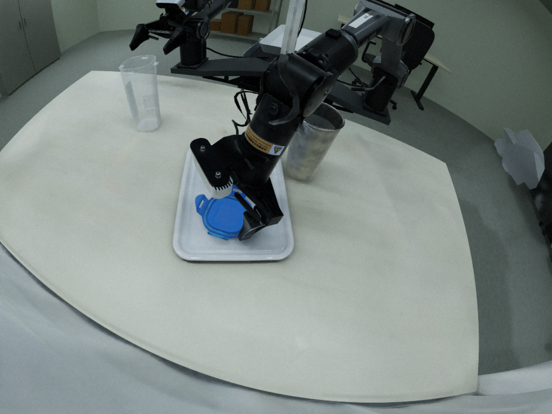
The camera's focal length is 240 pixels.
Q1. Please tell me the depth of the point at (x=261, y=135) as seen from the camera. (Unit: cm) Just the number.
A1. 26.6

Q2. Report the depth value at the clear container located at (x=135, y=82). (Unit: cm) Just the number.
A2. 37.3

Q3. How far is the point at (x=143, y=248) from where the picture was taken (cm)? Just the number.
A3. 33.9

Q4. Ranking the point at (x=194, y=256) and the point at (x=211, y=92) by distance from the camera, which comes out farther?
A4. point at (x=211, y=92)

Q5. At what distance from the camera does the point at (x=131, y=238) appear (cm)? Just the number.
A5. 34.3

Q6. distance camera the point at (x=213, y=299)
(Unit: cm) Just the number.
A6. 31.8

Q7. In this picture, how far from the camera is the point at (x=116, y=152) (cm)? Just the number.
A7. 43.7

